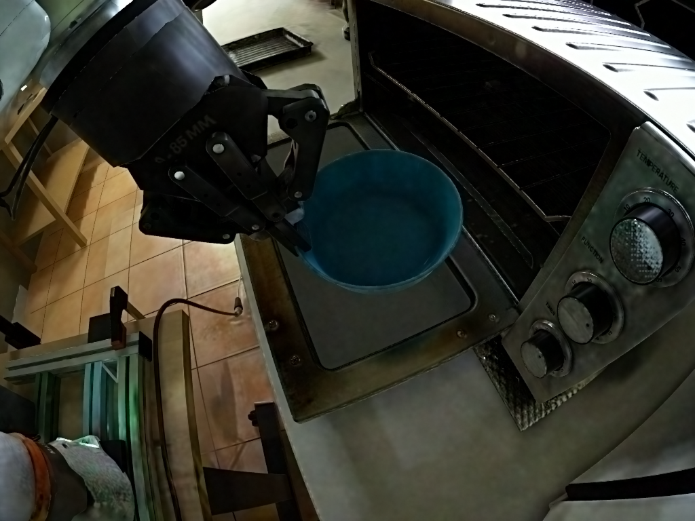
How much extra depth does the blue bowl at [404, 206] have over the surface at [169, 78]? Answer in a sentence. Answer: Along the optical axis, the blue bowl at [404, 206] lies beyond the surface at [169, 78] by 0.165 m.
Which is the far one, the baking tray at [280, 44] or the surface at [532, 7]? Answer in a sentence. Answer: As for the baking tray at [280, 44] and the surface at [532, 7], the farther away is the baking tray at [280, 44].
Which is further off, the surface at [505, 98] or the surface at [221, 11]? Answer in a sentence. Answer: Ranking the surface at [505, 98] and the surface at [221, 11] by depth, the farther comes out as the surface at [221, 11].
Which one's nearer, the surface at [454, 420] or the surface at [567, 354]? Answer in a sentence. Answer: Looking at the surface at [454, 420] and the surface at [567, 354], the camera sits closer to the surface at [567, 354].
